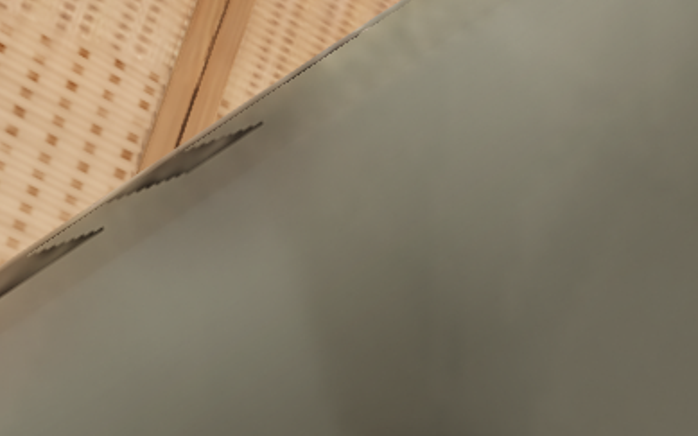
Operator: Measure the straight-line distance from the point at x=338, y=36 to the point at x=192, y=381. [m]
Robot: Best guess: 1.247 m.
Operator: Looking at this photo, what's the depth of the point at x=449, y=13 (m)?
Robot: It's about 0.173 m away.
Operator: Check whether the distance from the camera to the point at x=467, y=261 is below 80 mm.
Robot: no
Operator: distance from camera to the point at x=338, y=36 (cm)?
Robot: Maybe 139.4 cm.
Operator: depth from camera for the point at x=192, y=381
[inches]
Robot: I'd estimate 6.6 in.
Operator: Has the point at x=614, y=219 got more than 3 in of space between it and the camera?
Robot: yes
